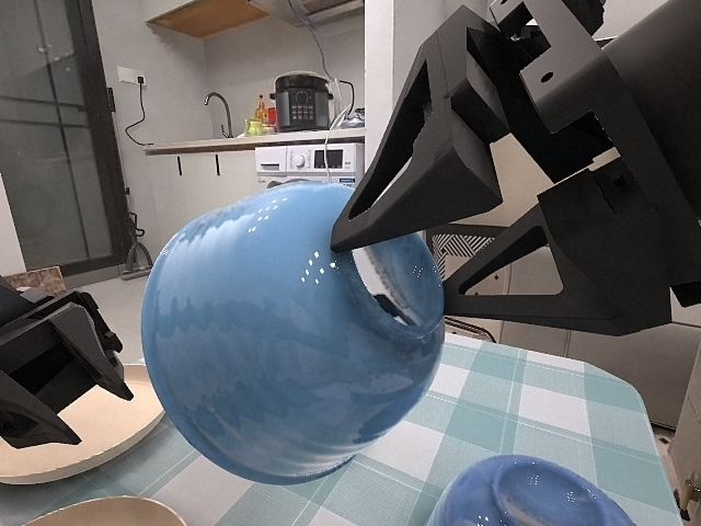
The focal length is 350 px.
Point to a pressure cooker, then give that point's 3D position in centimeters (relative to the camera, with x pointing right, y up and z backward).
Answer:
[296, 96], at (-26.6, 81.4, -174.1)

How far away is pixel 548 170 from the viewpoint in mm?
133

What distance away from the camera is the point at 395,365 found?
14.8 cm

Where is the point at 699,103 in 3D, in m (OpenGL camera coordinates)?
(0.076, 0.035, -0.077)

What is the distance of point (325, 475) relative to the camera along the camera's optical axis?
18.8 centimetres

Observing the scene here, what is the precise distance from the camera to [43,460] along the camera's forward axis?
38.6 cm

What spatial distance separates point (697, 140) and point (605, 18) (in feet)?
6.269

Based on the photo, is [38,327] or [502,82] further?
[38,327]

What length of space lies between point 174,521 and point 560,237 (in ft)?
1.194

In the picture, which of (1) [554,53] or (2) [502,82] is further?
(2) [502,82]

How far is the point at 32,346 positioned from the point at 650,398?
1.323 metres

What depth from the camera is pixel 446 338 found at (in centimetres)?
65.8

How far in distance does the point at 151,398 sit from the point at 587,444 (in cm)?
55.1

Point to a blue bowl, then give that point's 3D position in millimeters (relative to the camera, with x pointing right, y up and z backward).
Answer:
[299, 364], at (-19, -38, -133)

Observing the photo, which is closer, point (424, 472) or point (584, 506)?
point (584, 506)

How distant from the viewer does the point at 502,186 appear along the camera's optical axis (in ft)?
5.816

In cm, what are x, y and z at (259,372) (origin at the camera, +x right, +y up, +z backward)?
(-3.5, -4.1, -13.5)

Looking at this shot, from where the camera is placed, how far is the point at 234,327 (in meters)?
0.137

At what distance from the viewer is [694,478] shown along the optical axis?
0.651m
